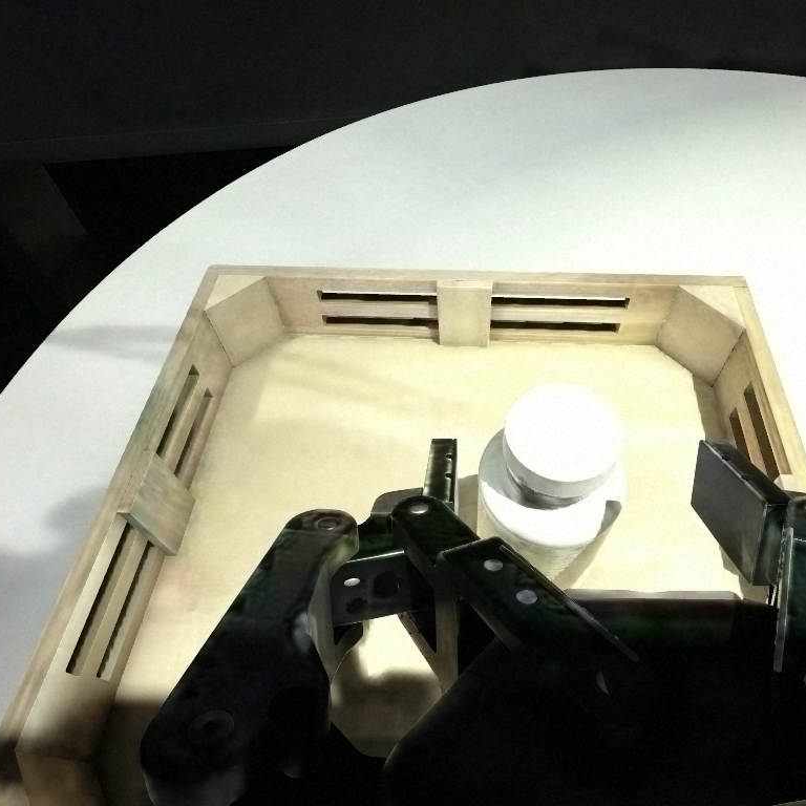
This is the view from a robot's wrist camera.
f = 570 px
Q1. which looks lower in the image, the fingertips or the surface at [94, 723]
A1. The surface at [94, 723]

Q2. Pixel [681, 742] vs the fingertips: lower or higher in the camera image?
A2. Lower

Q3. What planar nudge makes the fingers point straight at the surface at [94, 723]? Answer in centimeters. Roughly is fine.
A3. Left by 18 centimeters; down by 12 centimeters

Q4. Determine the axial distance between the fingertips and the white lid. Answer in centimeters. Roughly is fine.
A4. 2 centimeters

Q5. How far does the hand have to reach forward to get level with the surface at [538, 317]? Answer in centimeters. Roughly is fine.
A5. 18 centimeters

